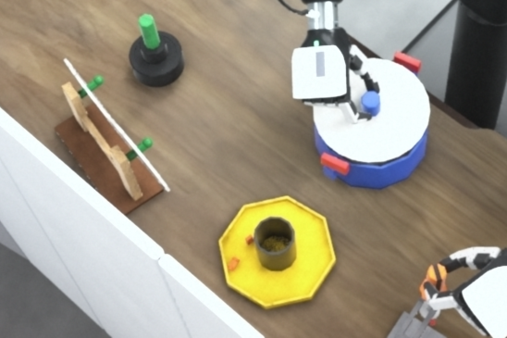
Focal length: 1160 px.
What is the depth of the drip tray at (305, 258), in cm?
186.7
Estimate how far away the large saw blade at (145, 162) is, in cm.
185.1
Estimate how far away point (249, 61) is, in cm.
205.3
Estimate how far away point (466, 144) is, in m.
1.949
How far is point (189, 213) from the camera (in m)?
1.927
